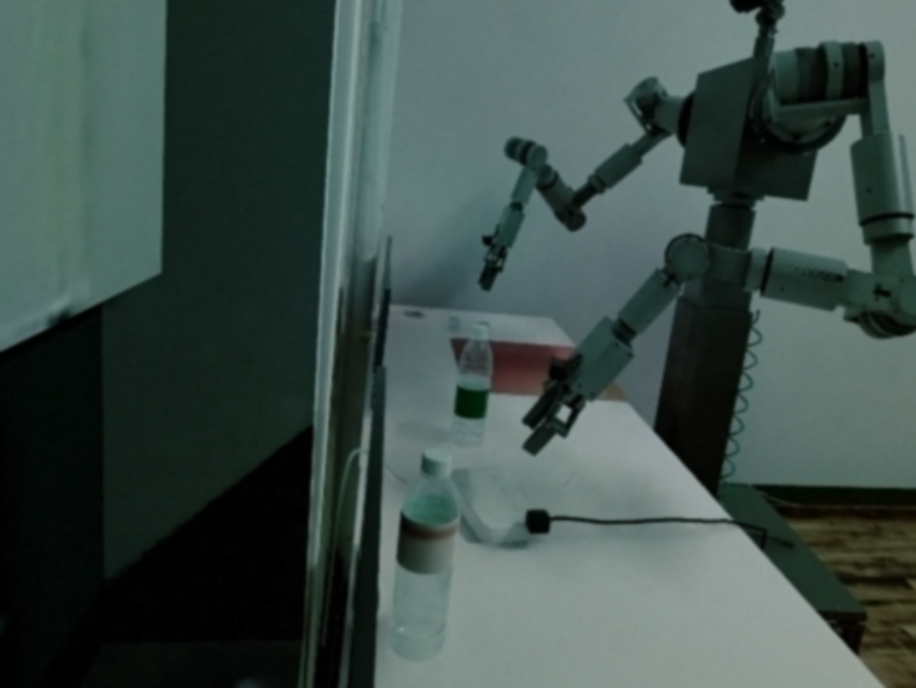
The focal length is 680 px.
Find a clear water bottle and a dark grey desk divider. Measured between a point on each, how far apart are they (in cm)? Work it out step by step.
Clear water bottle: pixel (463, 431), depth ≈ 122.3 cm
Dark grey desk divider: pixel (373, 490), depth ≈ 53.5 cm
Offset across the image ≈ 8.1 cm
Depth offset = 122.3 - 53.5 = 68.8 cm
Distance = √(offset across the image² + depth offset²) = √(8.1² + 68.8²) = 69.3 cm
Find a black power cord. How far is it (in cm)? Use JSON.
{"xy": [539, 516], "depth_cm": 93.1}
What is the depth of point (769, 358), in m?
2.75
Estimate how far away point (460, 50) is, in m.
2.25
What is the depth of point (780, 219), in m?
2.62
